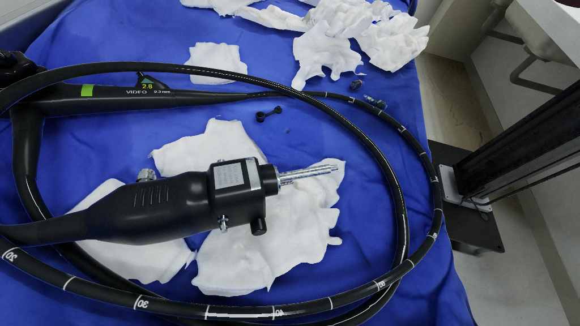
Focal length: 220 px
the black endoscope insertion hose located at (75, 285) to point (543, 139) dist: 102.5 cm
farther target (the crumpled gauze located at (341, 57), the black endoscope insertion hose located at (75, 285)): the crumpled gauze
the black endoscope connector cord located at (7, 93) depth estimate: 20.6 cm
distance from camera to point (543, 139): 64.1 cm
farthest of point (411, 30) and point (558, 28): point (558, 28)
